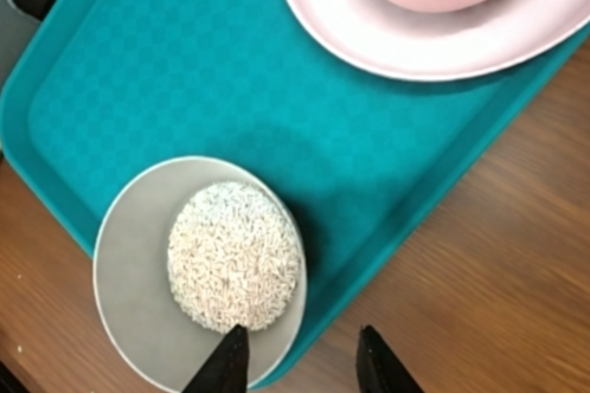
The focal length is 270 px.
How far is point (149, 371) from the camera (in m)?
0.14
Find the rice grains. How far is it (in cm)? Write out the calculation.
Location: (226, 236)
Endpoints: (217, 257), (229, 222)
Size in pixels = √((229 - 217)² + (257 - 222)²) = 37 px
True size ≈ 2.2 cm
Distance = focal length × true size / size in pixels = 270 × 2.2 / 37 = 16.1 cm
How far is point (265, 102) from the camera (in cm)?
18.2
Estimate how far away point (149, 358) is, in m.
0.15
